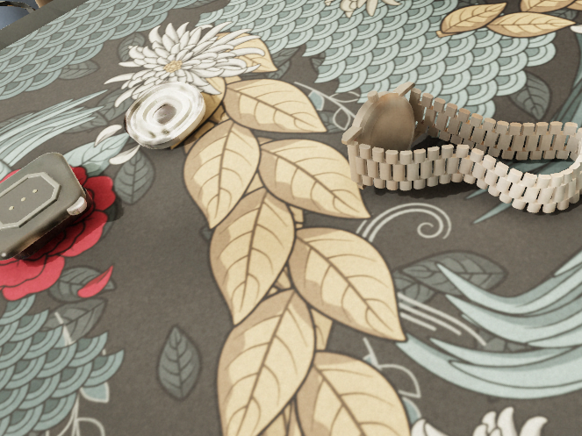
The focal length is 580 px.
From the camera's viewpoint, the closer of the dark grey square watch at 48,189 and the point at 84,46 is the dark grey square watch at 48,189.
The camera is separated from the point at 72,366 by 18.9 centimeters.
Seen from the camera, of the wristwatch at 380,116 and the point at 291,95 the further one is the point at 291,95.
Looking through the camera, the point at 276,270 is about 19.8 centimeters away.
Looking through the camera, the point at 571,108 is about 22.0 centimeters away.
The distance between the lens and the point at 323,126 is 24.0 centimeters.
